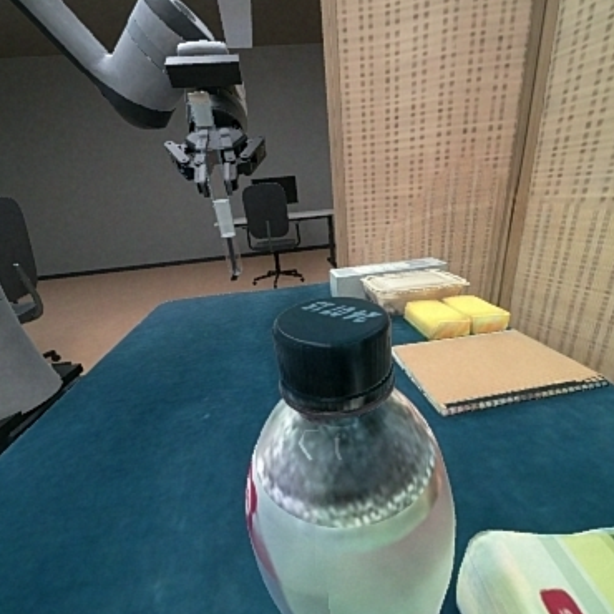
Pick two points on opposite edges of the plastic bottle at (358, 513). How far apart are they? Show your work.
Physical size ≈ 5.6 cm
Endpoints: (246, 513), (454, 513)
Size in pixels = 454 − 246 = 208 px
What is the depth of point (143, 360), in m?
0.532
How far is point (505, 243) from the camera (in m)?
0.883
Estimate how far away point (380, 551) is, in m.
0.072
